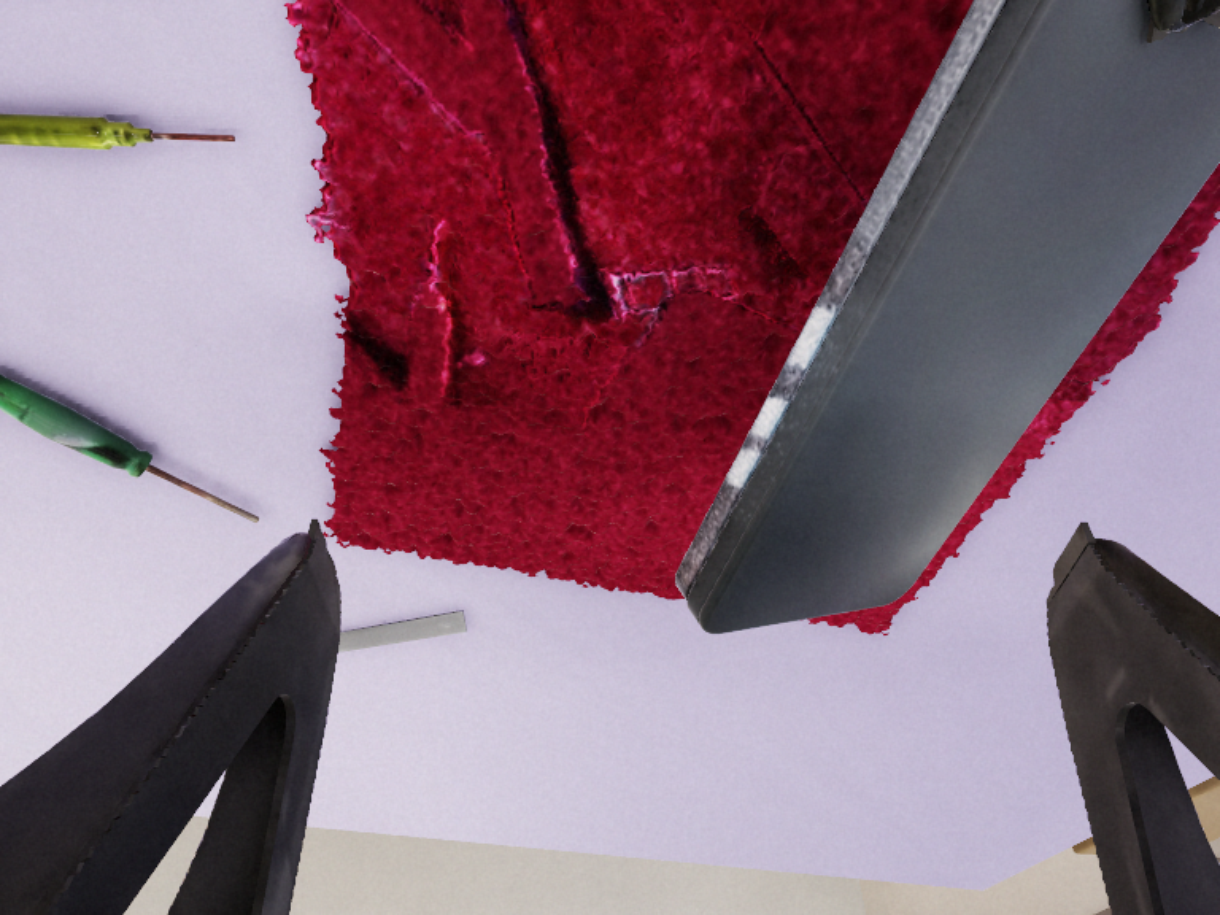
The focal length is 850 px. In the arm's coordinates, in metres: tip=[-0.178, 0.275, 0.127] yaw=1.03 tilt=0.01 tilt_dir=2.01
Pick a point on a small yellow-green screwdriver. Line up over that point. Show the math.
Small yellow-green screwdriver: at (30, 134)
Going straight down, the gripper lands at: (644, 83)
Offset right in the image ≈ -0.168 m
Offset up in the image ≈ -0.012 m
Image right, in the arm's axes = (cos(yaw), sin(yaw)) = (cos(1.03), sin(1.03)) = (0.515, 0.857)
Image up, in the arm's axes = (-sin(yaw), cos(yaw)) = (-0.857, 0.515)
Move = offset right * image right + offset up * image up = -0.168 * (0.515, 0.857) + (-0.012) * (-0.857, 0.515) = (-0.076, -0.150) m
New position = tip + move = (-0.178, 0.275) + (-0.076, -0.150) = (-0.254, 0.125) m
Length of the move = sqrt((-0.076)^2 + (-0.150)^2) = 0.168 m
Already lined up (within 0.02 m)? 0.168 >= 0.02, so no
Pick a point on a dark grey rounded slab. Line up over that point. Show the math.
Dark grey rounded slab: at (966, 43)
Going straight down, the gripper lands at: (644, 83)
Offset right in the image ≈ 0.044 m
Offset up in the image ≈ 0.042 m
Image right, in the arm's axes = (cos(yaw), sin(yaw)) = (cos(1.03), sin(1.03)) = (0.515, 0.857)
Image up, in the arm's axes = (-sin(yaw), cos(yaw)) = (-0.857, 0.515)
Move = offset right * image right + offset up * image up = 0.044 * (0.515, 0.857) + 0.042 * (-0.857, 0.515) = (-0.013, 0.059) m
New position = tip + move = (-0.178, 0.275) + (-0.013, 0.059) = (-0.191, 0.334) m
Length of the move = sqrt((-0.013)^2 + 0.059^2) = 0.060 m
Already lined up (within 0.02 m)? 0.060 >= 0.02, so no
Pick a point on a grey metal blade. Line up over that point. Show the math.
Grey metal blade: at (369, 637)
Going straight down, the gripper lands at: (644, 83)
Offset right in the image ≈ -0.123 m
Offset up in the image ≈ -0.259 m
Image right, in the arm's axes = (cos(yaw), sin(yaw)) = (cos(1.03), sin(1.03)) = (0.515, 0.857)
Image up, in the arm's axes = (-sin(yaw), cos(yaw)) = (-0.857, 0.515)
Move = offset right * image right + offset up * image up = -0.123 * (0.515, 0.857) + (-0.259) * (-0.857, 0.515) = (0.159, -0.239) m
New position = tip + move = (-0.178, 0.275) + (0.159, -0.239) = (-0.019, 0.036) m
Length of the move = sqrt(0.159^2 + (-0.239)^2) = 0.287 m
Already lined up (within 0.02 m)? 0.287 >= 0.02, so no
